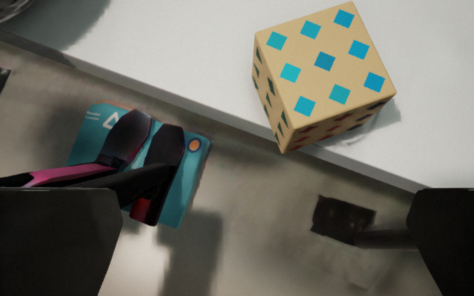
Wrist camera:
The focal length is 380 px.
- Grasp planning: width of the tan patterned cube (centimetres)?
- 7.5 centimeters.
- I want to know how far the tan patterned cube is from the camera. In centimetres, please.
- 19.4 centimeters.
